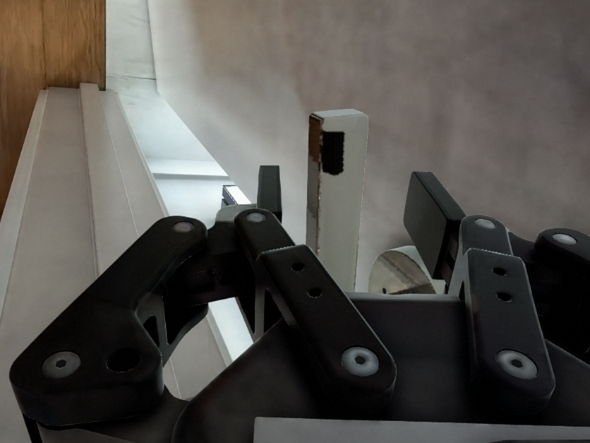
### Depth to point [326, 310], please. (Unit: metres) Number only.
0.085

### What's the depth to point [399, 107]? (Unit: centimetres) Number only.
23.9

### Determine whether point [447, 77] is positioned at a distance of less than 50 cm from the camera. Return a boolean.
true

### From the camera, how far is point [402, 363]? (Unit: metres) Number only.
0.085

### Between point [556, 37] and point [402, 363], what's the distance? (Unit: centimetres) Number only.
13.0

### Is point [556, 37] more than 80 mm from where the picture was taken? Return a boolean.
true

